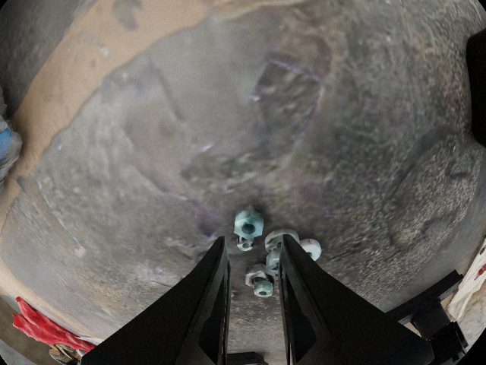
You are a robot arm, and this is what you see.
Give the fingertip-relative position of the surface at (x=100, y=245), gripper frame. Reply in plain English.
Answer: 127 mm left, 41 mm down and 26 mm forward, gripper frame.
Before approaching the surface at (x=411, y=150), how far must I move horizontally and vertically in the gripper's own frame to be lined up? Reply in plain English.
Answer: Aligning the claw with the surface at (x=411, y=150) in the gripper's own frame takes 105 mm right and 44 mm up.
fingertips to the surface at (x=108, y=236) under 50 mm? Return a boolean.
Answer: false
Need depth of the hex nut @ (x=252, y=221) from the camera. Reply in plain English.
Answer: 110 mm from the camera.
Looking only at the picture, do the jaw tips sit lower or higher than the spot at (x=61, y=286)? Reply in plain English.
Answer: In the picture, the jaw tips appear higher than the spot at (x=61, y=286).
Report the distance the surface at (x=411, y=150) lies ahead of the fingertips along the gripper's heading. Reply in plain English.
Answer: Roughly 29 mm ahead of the tips.
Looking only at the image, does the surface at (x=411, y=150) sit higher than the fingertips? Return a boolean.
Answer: True.
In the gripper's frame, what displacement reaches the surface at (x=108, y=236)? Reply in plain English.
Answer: The hand-frame displacement from the fingertips to the surface at (x=108, y=236) is 111 mm left, 28 mm down and 26 mm forward.
